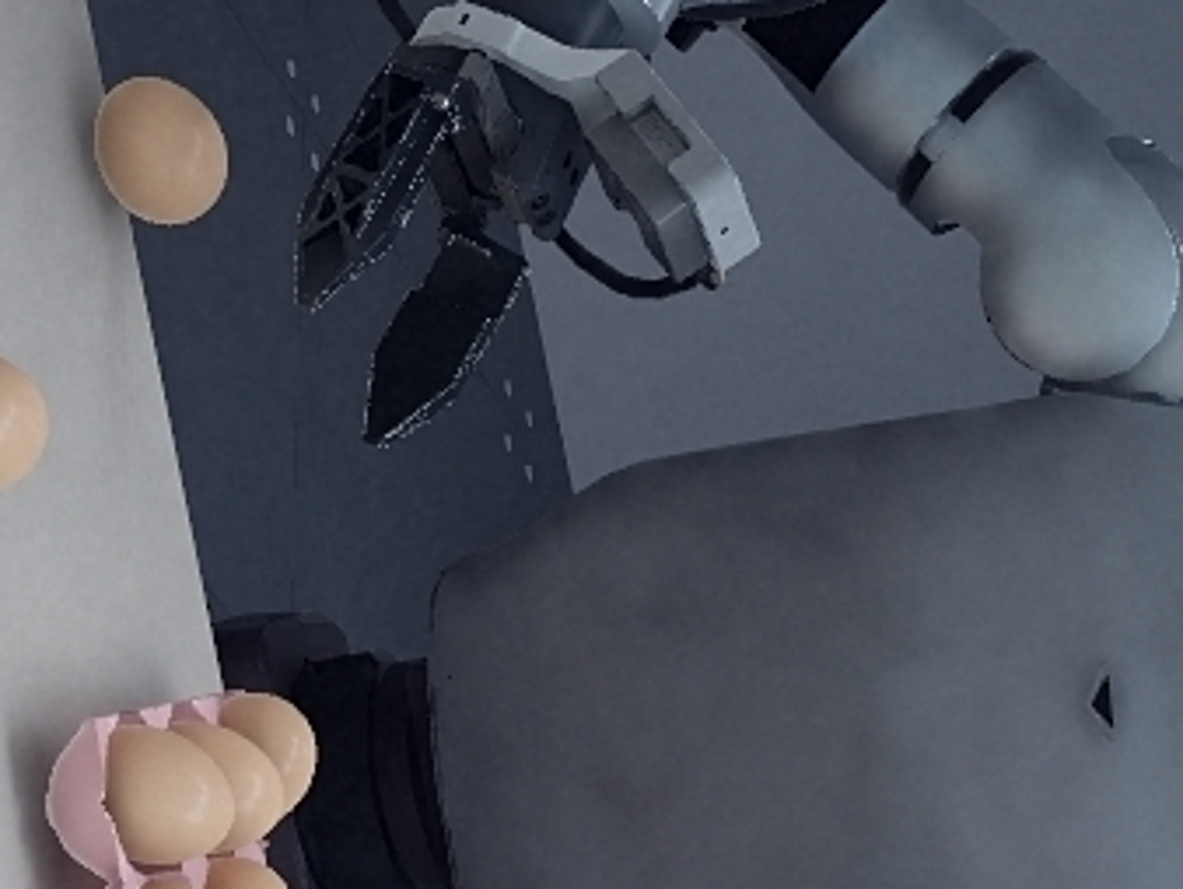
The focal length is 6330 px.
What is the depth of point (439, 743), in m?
2.180
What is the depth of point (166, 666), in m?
1.968
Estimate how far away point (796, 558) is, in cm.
210.5
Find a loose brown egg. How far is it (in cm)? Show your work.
Location: (169, 173)
Opposite edges: (161, 81), (161, 223)
Size in the image = 223 − 81 = 142 px
Physical size ≈ 4.5 cm
Distance = focal length × physical size / size in the image = 6330 × 4.5 / 142 = 200.6 cm
